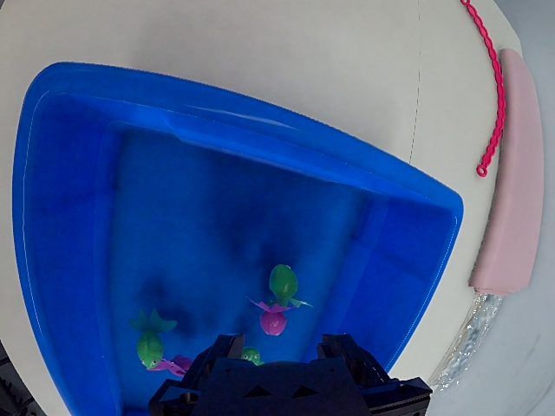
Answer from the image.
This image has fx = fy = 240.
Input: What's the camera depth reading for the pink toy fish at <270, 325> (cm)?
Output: Approximately 13.7 centimetres
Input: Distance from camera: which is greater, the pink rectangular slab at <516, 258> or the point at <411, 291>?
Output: The pink rectangular slab at <516, 258>
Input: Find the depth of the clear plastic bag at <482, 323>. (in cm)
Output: Approximately 31.5 centimetres
